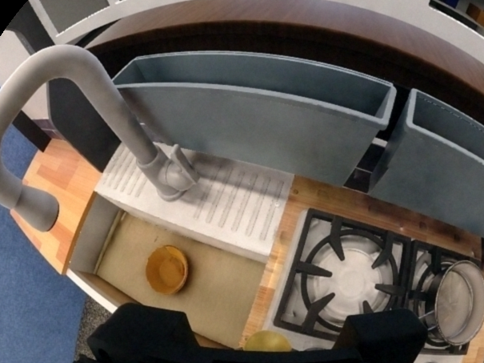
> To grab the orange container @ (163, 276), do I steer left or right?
Left.
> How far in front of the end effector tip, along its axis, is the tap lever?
Approx. 0.125 metres.
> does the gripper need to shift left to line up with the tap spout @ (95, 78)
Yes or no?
Yes.
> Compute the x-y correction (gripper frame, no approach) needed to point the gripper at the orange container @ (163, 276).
0.178 metres to the left; 0.057 metres down.
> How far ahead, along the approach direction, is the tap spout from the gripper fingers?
Approx. 0.020 metres.
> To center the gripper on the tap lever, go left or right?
Left.
